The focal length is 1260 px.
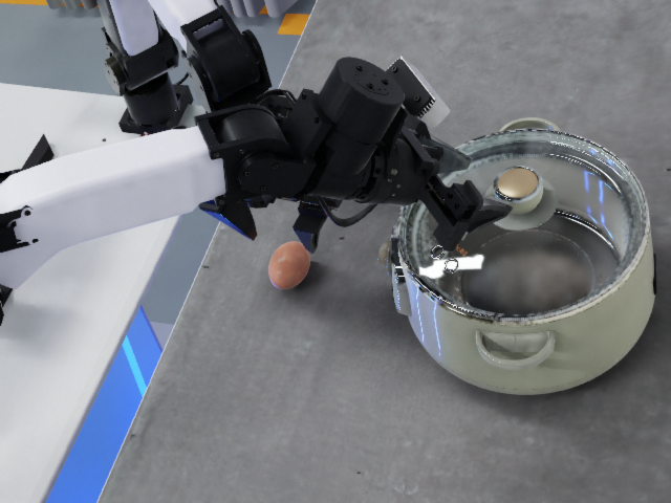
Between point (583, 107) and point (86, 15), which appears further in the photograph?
point (86, 15)

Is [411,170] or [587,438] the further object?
[587,438]

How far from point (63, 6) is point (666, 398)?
87.75 inches

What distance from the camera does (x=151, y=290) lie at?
242.2cm

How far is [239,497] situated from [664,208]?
1.782 ft

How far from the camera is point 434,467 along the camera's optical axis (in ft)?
3.931

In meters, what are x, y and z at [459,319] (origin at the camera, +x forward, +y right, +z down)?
(1.147, 0.113, 0.062)

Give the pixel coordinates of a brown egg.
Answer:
[296, 267]

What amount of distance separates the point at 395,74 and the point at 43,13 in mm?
2196

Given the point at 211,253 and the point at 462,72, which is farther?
the point at 462,72

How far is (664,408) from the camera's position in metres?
1.193

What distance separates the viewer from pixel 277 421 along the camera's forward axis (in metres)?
1.265

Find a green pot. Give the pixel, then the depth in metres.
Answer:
(581,344), 1.151 metres

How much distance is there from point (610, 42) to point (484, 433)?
565 mm

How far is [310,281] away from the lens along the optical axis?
1374 mm

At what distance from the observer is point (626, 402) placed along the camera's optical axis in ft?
3.952

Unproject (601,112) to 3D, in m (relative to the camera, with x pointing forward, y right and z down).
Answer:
(1.455, 0.307, -0.160)

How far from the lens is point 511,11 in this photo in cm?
159.8

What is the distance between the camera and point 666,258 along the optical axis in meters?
1.305
